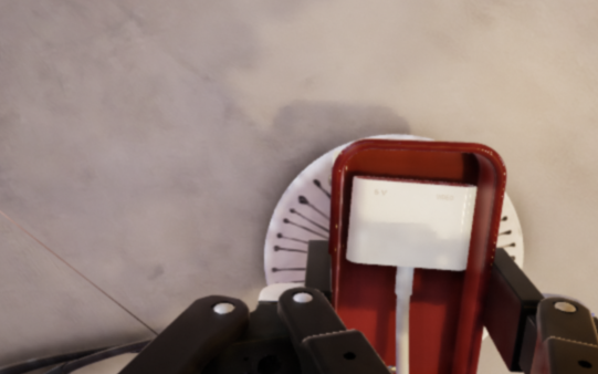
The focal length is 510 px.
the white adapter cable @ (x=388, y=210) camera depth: 152 mm.
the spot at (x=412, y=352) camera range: 177 mm.
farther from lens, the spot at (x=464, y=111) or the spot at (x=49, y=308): The spot at (x=49, y=308).
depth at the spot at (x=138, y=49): 194 mm.
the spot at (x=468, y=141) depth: 194 mm.
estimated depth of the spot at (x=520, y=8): 181 mm.
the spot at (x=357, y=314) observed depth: 174 mm.
